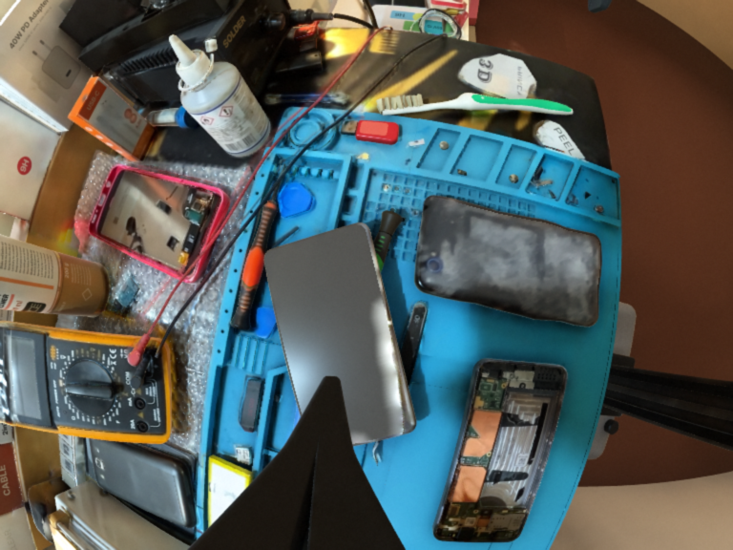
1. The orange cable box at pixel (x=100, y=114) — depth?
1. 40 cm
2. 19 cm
2
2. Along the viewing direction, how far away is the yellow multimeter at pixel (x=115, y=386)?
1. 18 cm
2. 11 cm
1
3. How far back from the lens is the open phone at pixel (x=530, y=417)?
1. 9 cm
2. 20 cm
2
